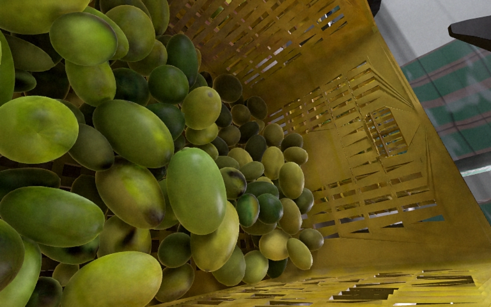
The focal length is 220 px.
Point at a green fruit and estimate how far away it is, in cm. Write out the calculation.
Location: (194, 201)
Edges: (185, 147), (207, 234)
Apparent size = √((207 - 185)² + (234 - 147)²) = 90 px
Physical size ≈ 6.7 cm
Distance = focal length × physical size / apparent size = 220 × 6.7 / 90 = 16.4 cm
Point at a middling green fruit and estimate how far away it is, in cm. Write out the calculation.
Location: (155, 147)
Edges: (120, 155), (148, 110)
Apparent size = √((148 - 120)² + (155 - 110)²) = 53 px
Physical size ≈ 3.9 cm
Distance = focal length × physical size / apparent size = 220 × 3.9 / 53 = 16.2 cm
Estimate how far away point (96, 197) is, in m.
0.17
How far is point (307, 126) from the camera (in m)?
0.38
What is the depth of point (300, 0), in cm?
29.2
